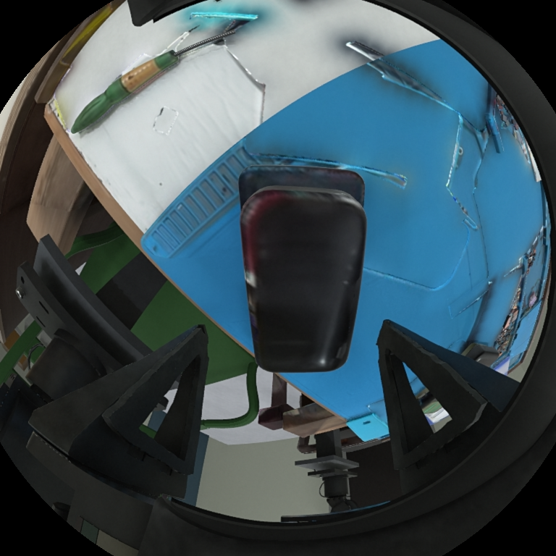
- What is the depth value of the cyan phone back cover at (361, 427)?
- 27.5 cm
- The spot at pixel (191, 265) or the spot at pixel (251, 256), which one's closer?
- the spot at pixel (251, 256)
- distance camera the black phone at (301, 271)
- 10.0 cm
